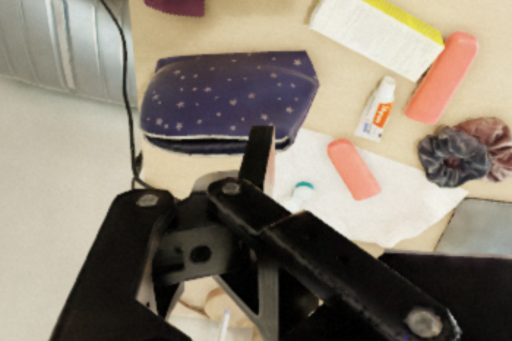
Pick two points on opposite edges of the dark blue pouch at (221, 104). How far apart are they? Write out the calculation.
True size ≈ 18.1 cm
Edge pixels: (140, 108), (312, 101)
Size in pixels = √((312 − 140)² + (108 − 101)²) = 172 px
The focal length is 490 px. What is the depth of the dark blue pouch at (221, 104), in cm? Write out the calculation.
Depth = focal length × true size / size in pixels = 490 × 18.1 / 172 = 51.6 cm
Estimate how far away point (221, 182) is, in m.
0.118
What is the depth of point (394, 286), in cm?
8.2
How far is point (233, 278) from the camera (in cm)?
12.2
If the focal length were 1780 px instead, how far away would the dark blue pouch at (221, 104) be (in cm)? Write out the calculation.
Depth = focal length × true size / size in pixels = 1780 × 18.1 / 172 = 187.3 cm
